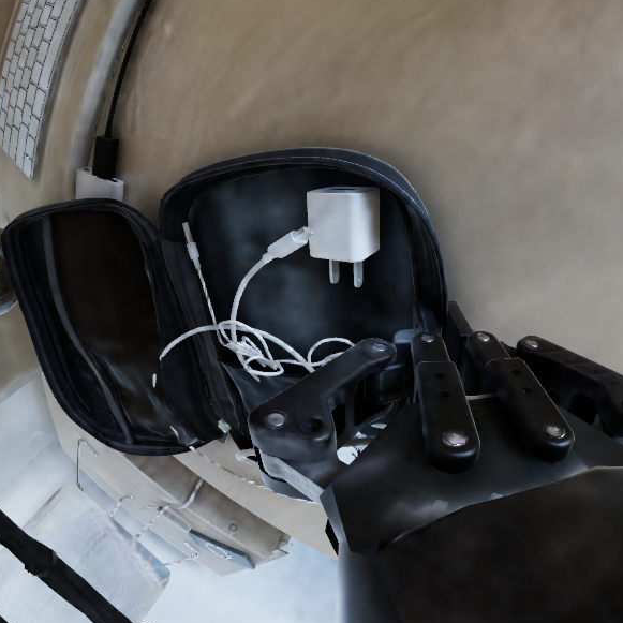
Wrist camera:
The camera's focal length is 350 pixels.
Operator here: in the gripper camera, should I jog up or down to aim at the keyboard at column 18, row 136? up
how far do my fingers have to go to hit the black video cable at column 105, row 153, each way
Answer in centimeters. left: 21.2, then up: 9.6, then forward: 4.7
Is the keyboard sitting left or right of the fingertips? left
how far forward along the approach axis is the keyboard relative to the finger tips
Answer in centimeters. 6.0
